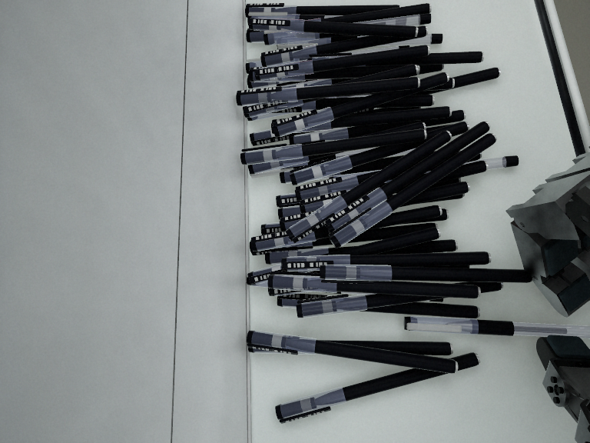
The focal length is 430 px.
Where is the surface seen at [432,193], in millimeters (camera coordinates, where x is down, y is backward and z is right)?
(-22, -328, 106)

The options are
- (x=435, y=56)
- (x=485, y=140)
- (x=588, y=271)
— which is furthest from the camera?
(x=435, y=56)

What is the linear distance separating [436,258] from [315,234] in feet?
0.299

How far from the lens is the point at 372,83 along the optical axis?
341mm

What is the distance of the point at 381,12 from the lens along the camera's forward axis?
1.257 feet

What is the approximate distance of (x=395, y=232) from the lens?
33.3cm

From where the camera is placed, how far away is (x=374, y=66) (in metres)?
0.368

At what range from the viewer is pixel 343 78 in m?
0.380

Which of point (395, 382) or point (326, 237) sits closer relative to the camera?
point (395, 382)

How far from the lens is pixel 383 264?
0.308m

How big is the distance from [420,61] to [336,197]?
0.144m

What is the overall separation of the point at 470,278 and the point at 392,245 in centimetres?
5.8

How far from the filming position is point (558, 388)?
25.1cm

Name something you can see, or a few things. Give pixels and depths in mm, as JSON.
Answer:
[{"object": "black pen", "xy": [446, 257], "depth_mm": 303}, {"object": "clear barrelled pen", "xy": [485, 326], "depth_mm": 303}]

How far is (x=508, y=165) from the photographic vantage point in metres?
0.339

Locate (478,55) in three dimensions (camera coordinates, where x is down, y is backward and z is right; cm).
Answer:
(-13.9, -35.8, 15.4)

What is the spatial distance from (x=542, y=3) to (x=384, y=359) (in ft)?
1.158

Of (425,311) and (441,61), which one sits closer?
(425,311)
